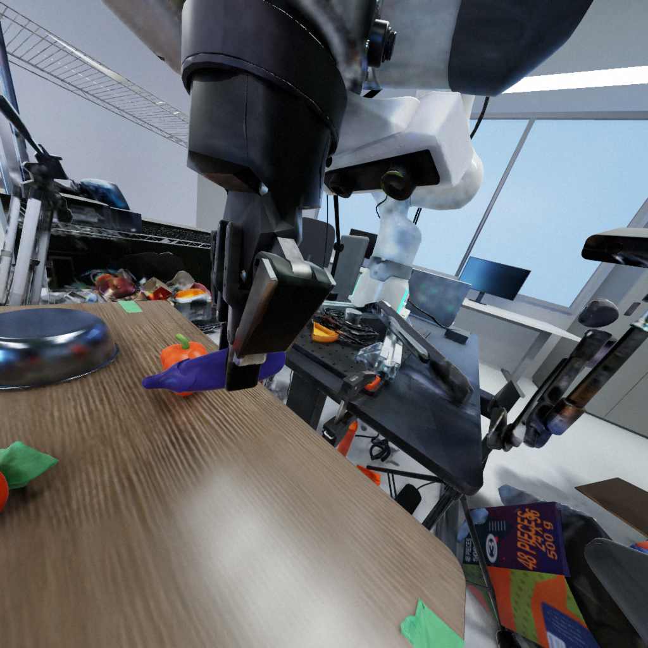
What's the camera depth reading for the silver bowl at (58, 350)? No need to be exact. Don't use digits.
nine inches
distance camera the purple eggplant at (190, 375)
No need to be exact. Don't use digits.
five inches
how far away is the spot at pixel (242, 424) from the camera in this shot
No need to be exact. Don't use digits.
nine inches
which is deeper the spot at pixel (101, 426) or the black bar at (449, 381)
the black bar at (449, 381)
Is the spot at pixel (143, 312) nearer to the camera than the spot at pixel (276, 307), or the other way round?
the spot at pixel (276, 307)
